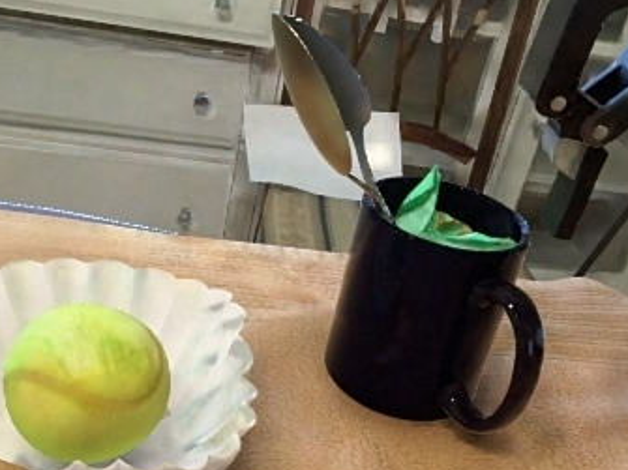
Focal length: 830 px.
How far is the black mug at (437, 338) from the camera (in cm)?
42.2
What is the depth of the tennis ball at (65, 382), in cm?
30.5
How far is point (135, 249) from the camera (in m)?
0.499
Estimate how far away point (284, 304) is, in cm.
47.4
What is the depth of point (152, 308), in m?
0.392
